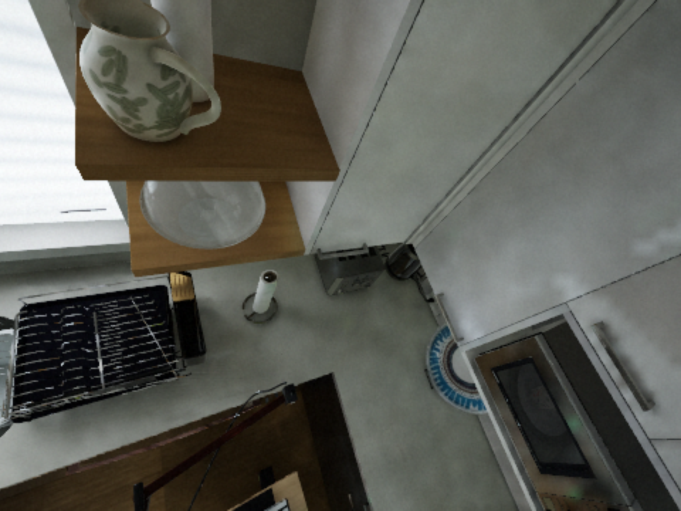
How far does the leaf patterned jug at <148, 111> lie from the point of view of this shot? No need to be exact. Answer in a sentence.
It's about 19 in away.

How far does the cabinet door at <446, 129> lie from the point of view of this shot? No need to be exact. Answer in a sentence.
It's about 25 in away.

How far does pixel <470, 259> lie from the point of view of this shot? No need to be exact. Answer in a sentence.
It's about 35 in away.

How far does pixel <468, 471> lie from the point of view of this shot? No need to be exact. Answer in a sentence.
It's about 50 in away.

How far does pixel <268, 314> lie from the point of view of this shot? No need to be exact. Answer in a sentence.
It's about 54 in away.

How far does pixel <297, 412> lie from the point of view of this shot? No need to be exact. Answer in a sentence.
It's about 80 in away.

